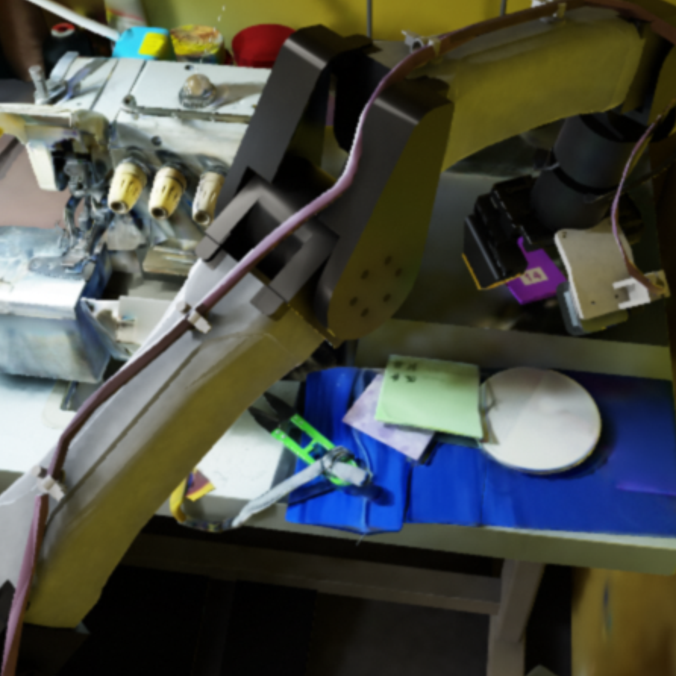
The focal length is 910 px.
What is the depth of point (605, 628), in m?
1.117
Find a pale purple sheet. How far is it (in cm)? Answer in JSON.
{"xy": [391, 435], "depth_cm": 68.1}
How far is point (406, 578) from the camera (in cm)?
129.1
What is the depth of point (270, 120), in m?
0.440
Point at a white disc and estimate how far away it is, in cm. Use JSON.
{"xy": [547, 422], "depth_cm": 69.0}
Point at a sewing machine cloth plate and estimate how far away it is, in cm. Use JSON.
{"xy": [2, 306], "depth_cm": 66.1}
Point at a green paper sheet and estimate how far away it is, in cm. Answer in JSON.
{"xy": [403, 393], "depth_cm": 69.8}
